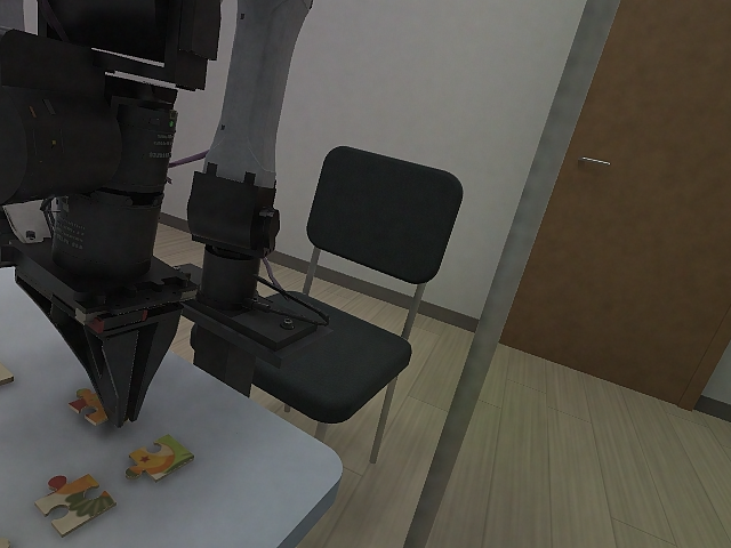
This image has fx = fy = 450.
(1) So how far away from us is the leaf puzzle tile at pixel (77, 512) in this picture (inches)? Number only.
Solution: 9.6
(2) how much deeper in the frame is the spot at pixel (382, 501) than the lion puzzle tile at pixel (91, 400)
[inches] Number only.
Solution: 37.8
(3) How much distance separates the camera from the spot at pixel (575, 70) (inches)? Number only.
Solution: 13.6
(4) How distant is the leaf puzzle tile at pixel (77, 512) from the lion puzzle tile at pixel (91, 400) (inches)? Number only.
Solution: 3.4
